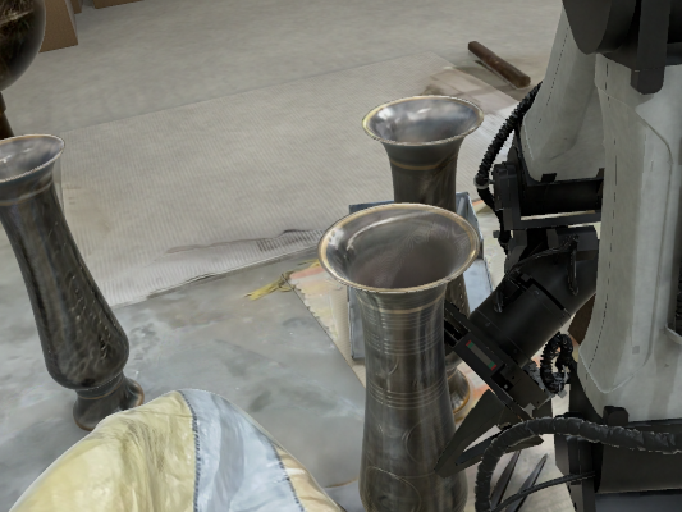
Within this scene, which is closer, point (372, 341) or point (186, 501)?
point (372, 341)

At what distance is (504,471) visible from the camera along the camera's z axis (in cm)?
70.0

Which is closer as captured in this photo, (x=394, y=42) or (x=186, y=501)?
(x=186, y=501)

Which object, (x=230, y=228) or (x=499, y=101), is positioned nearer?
(x=230, y=228)

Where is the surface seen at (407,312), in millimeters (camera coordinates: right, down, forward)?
(44, 37, 454)

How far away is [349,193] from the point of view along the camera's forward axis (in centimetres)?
121.1

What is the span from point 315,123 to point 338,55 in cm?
46.0

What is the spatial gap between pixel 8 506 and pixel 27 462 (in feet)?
0.190

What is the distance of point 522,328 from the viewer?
525 mm

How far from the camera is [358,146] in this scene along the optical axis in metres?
1.365

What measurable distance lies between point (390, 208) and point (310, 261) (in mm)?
560

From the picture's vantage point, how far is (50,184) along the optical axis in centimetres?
66.7

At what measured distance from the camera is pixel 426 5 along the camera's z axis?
2.171m

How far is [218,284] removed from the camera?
1.034 metres

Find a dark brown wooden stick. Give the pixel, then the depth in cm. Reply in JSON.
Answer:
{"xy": [499, 63], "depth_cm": 161.0}

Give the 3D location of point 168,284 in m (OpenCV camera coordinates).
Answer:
(-0.262, 0.044, 1.036)

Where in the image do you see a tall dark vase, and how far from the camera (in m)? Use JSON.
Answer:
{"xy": [401, 247], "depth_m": 0.503}

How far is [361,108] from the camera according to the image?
5.006 ft

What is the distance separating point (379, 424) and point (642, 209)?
27.1cm
